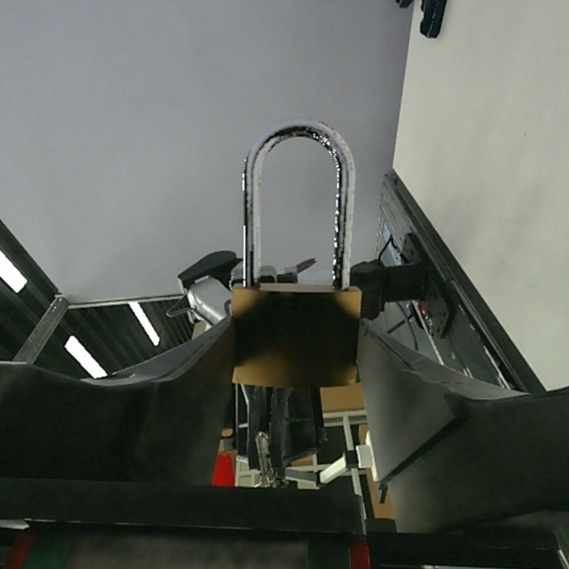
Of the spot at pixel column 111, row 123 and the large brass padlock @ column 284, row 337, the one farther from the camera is the spot at pixel column 111, row 123.
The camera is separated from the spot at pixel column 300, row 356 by 6 in.
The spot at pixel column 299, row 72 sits 23 in from the camera.
